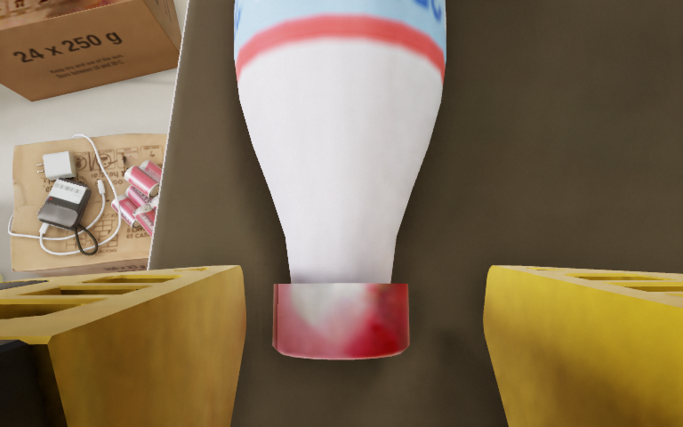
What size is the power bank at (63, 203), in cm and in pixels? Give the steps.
Physical size ≈ 8.7 cm
Endpoints: (55, 226), (72, 181)
Size in the image = √((72 − 55)² + (226 − 181)²) = 48 px
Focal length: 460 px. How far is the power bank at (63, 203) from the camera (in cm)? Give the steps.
Depth = focal length × physical size / size in the image = 460 × 8.7 / 48 = 83.4 cm
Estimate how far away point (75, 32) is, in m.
0.928
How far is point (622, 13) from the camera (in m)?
0.126
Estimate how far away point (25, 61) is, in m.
0.975
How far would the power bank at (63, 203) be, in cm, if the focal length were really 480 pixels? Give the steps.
Depth = focal length × physical size / size in the image = 480 × 8.7 / 48 = 87.0 cm
